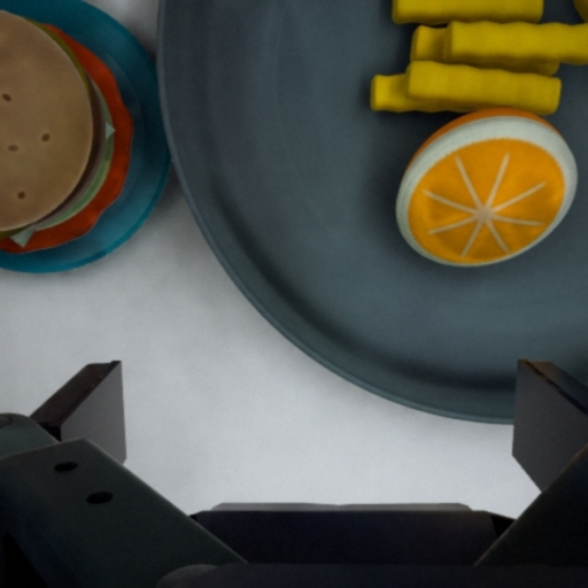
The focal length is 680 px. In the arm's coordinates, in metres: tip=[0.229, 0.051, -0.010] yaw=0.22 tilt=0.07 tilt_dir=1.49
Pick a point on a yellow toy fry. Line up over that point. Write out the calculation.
Yellow toy fry: at (510, 39)
Spot straight below the gripper: (304, 336)
Gap right in the picture ≈ 0.070 m
Gap up in the picture ≈ 0.100 m
Picture right, in the arm's axes = (cos(yaw), sin(yaw)) = (cos(0.22), sin(0.22)) = (0.976, 0.218)
Picture up, in the arm's axes = (-sin(yaw), cos(yaw)) = (-0.218, 0.976)
Move = gap right × picture right + gap up × picture up = 0.070 × (0.976, 0.218) + 0.100 × (-0.218, 0.976) = (0.047, 0.113) m
New position = tip + move = (0.229, 0.051) + (0.047, 0.113) = (0.276, 0.164) m
Distance to move = √(0.047² + 0.113²) = 0.122 m
Already lined up (within 0.02 m)? 0.122 ≥ 0.02, so no
